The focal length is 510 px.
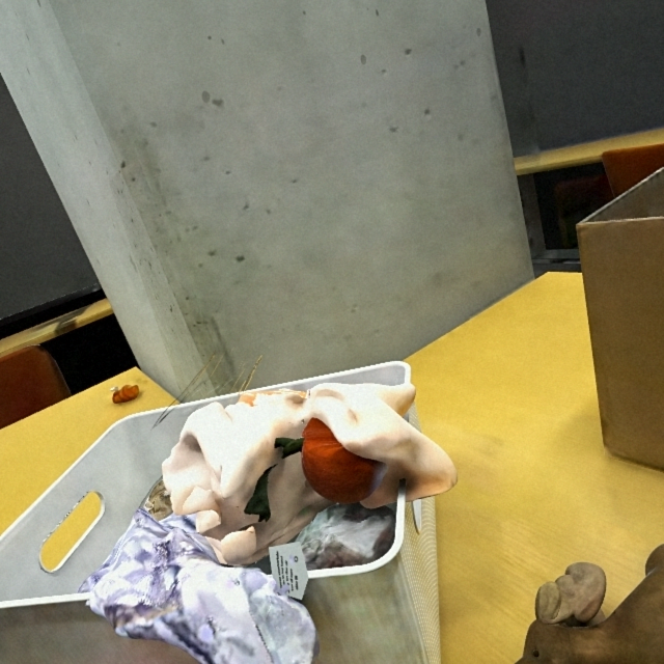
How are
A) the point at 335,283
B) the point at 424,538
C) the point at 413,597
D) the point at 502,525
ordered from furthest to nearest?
1. the point at 335,283
2. the point at 502,525
3. the point at 424,538
4. the point at 413,597

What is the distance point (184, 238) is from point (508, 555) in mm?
559

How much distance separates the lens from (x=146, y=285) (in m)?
0.866

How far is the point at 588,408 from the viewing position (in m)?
0.655

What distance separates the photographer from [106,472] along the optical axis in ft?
1.997

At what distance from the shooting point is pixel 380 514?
38.6 cm

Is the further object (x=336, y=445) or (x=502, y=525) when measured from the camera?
(x=502, y=525)

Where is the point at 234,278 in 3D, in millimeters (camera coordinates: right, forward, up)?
(-145, 765, 80)

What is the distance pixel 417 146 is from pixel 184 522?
0.743 metres

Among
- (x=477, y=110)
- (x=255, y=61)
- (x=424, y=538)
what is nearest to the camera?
(x=424, y=538)

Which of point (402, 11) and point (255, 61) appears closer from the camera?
point (255, 61)

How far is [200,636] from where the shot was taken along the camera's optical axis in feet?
0.996

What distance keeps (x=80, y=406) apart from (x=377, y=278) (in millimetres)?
861

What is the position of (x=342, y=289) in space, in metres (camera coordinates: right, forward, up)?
(0.019, 0.873, 0.072)

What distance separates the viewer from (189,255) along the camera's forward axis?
724mm

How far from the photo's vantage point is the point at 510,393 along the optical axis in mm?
742

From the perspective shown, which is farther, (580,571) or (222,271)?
(222,271)

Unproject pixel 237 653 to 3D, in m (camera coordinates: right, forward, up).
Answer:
(-0.056, 0.301, -0.189)

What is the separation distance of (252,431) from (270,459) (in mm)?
25

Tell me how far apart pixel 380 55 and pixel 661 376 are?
0.671 meters

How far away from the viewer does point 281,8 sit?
75.4 centimetres

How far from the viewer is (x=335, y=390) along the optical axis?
1.248 ft

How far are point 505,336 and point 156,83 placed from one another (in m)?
0.685
